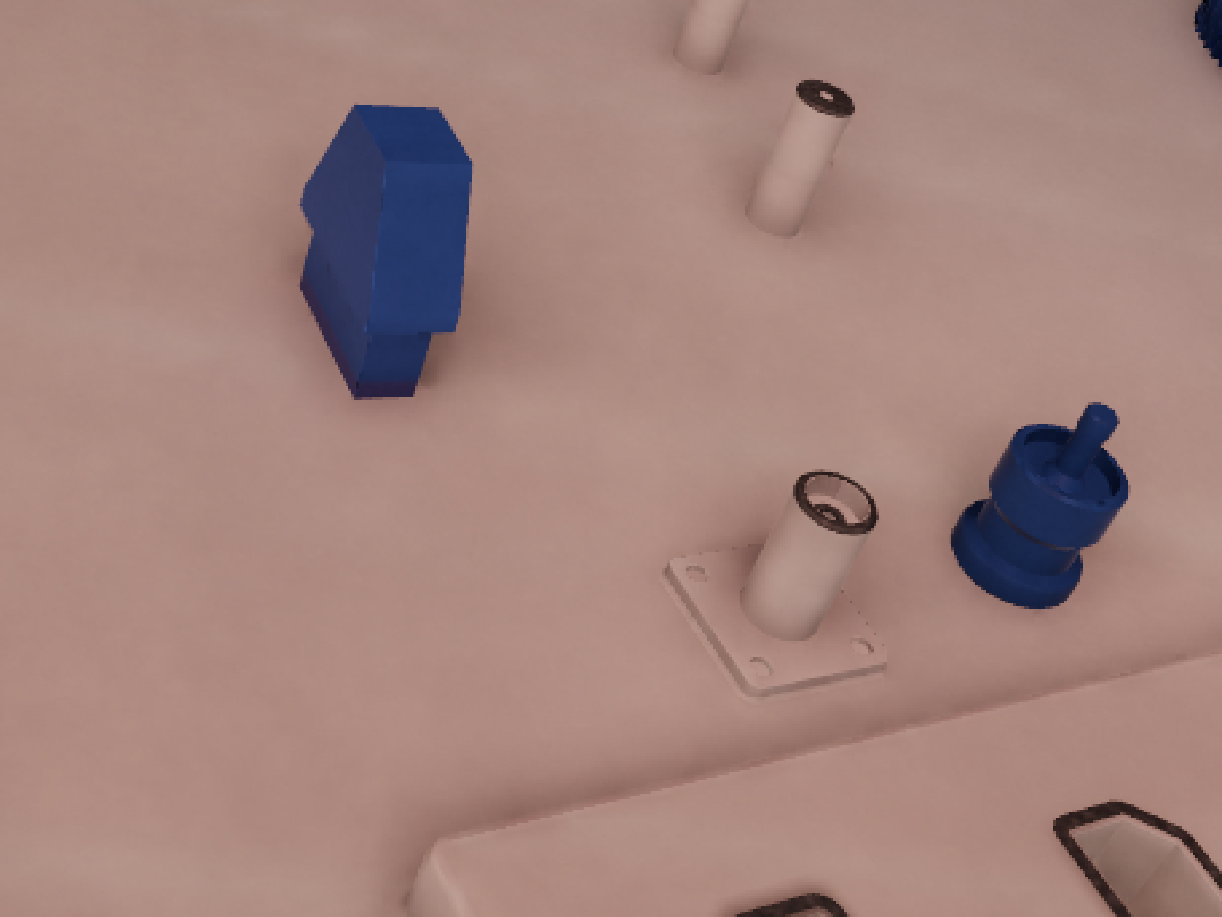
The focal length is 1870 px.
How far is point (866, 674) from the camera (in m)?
0.182
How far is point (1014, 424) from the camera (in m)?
0.225
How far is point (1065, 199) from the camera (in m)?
0.275
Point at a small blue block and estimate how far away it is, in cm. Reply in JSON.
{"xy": [400, 277], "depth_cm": 18.0}
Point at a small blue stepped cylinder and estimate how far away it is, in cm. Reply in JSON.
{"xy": [1054, 521], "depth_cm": 19.1}
